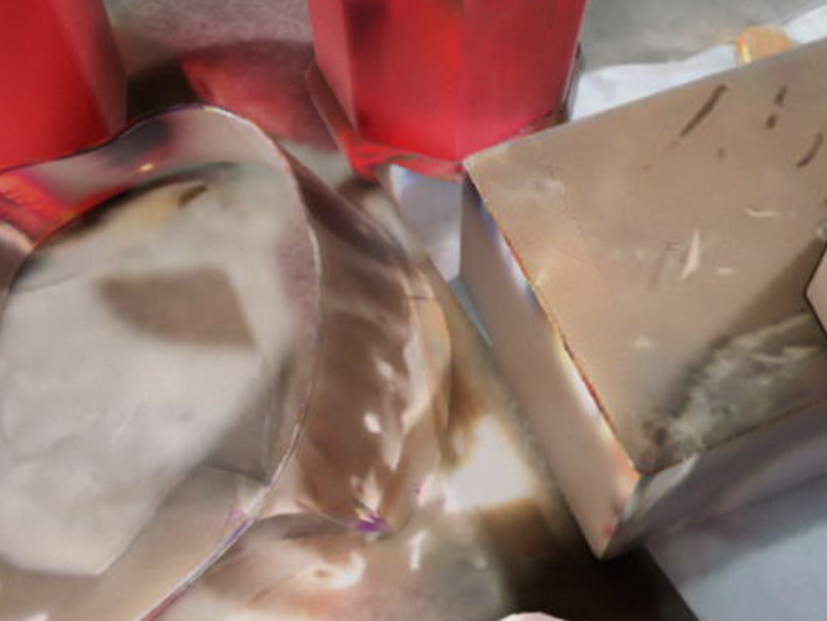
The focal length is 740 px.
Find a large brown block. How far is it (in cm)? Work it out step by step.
Pixel: (724, 222)
Opposite edges: (685, 83), (814, 475)
Size in pixels = sqrt((814 - 685)**2 + (475 - 83)**2) = 413 px
True size ~ 19.8 cm
Distance = focal length * true size / size in pixels = 740 * 19.8 / 413 = 35.5 cm
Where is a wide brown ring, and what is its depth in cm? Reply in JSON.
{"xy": [359, 399], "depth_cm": 33.4}
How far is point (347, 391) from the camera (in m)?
0.328
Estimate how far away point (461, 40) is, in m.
0.355
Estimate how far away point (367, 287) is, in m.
0.361
